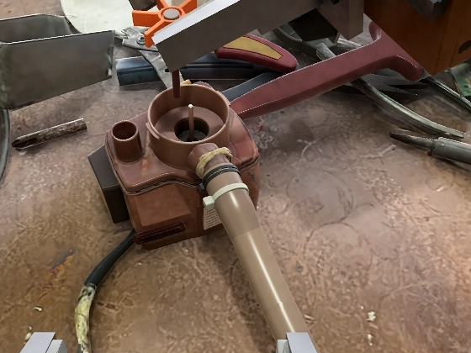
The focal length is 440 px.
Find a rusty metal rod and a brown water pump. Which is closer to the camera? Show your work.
Rusty metal rod: at (75, 127), depth ≈ 31.8 cm
Brown water pump: at (140, 155), depth ≈ 24.1 cm
Compare the depths: 24.1 < 31.8
Closer: brown water pump
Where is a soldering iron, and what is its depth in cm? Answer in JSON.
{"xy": [444, 148], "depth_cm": 29.7}
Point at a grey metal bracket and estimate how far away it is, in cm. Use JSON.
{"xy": [5, 58], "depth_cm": 25.2}
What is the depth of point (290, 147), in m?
0.314
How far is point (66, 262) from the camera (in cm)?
26.7
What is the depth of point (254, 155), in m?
0.244
